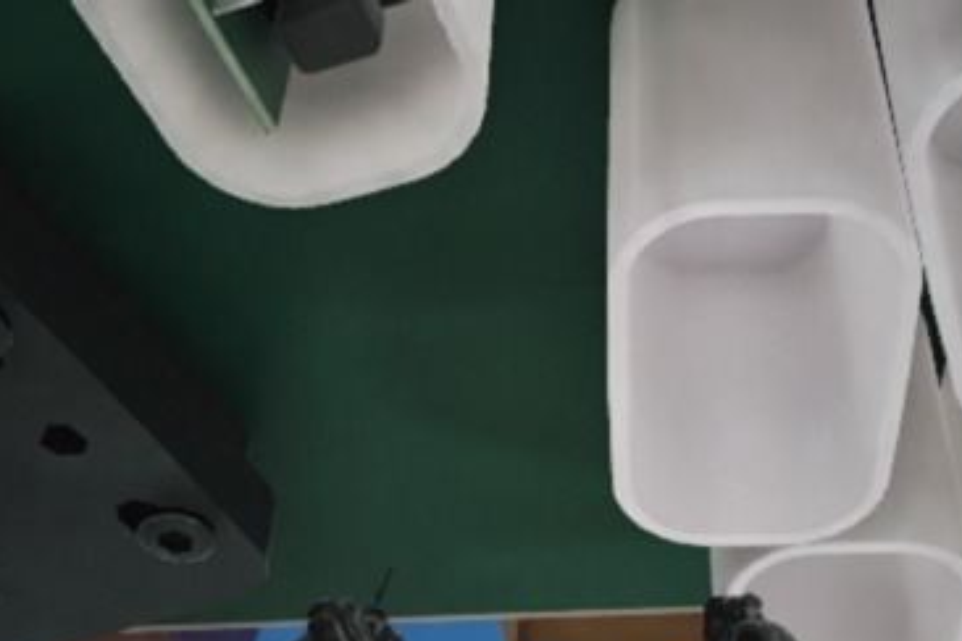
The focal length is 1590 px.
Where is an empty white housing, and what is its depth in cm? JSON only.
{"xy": [808, 219], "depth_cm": 19.0}
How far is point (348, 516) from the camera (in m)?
0.236
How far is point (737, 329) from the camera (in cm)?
19.0
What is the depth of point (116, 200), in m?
0.192
